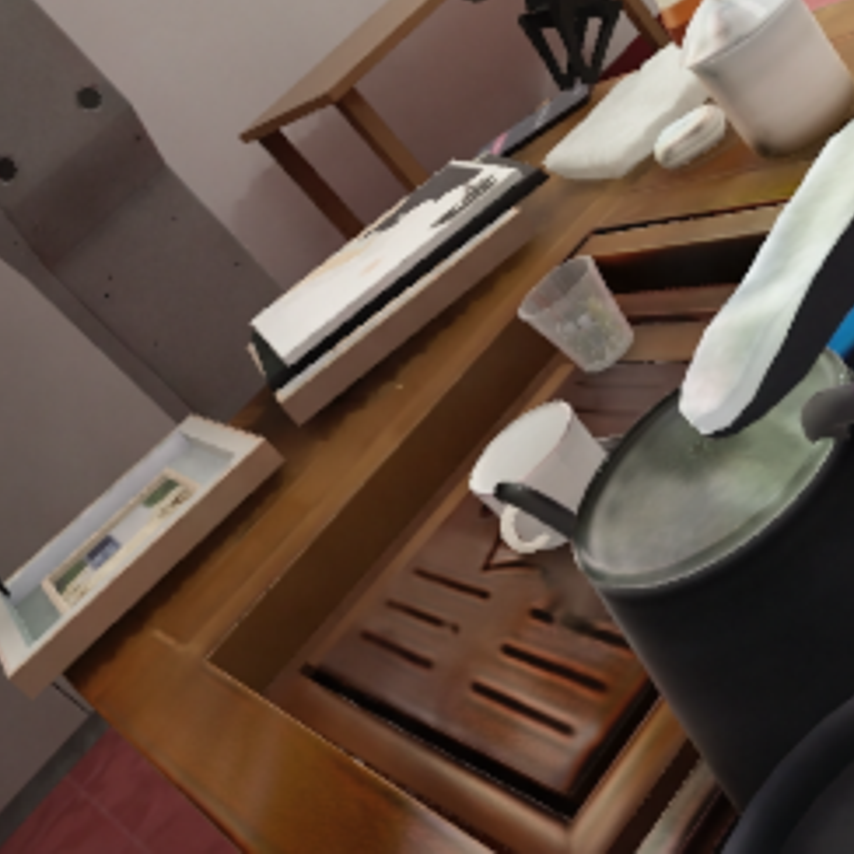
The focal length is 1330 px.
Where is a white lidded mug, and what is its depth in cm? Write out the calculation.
Location: (778, 82)
Edges: (749, 36), (824, 139)
Size in the image = √((824 − 749)² + (139 − 36)²) = 127 px
Actual size ≈ 8.8 cm
Depth = focal length × actual size / size in the image = 1330 × 8.8 / 127 = 92.2 cm
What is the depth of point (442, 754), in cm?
70.6
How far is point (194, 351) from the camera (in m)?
1.571
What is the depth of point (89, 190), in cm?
148.3
